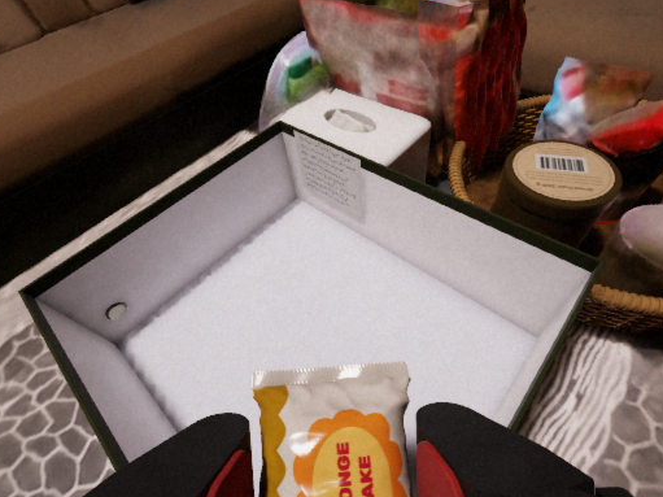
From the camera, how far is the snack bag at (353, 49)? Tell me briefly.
The distance between the lens and the snack bag at (353, 49) is 15.7 inches.
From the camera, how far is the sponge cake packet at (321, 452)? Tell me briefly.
The distance between the lens and the sponge cake packet at (321, 452) is 5.1 inches.
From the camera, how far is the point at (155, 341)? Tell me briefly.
The distance between the lens and the point at (155, 341) is 14.4 inches.
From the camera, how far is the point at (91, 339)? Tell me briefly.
The distance between the lens and the point at (91, 339) is 12.6 inches.
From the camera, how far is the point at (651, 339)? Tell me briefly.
The distance between the lens and the point at (651, 339) is 12.1 inches.
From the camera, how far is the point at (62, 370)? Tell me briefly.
The distance between the lens and the point at (62, 370) is 9.0 inches.
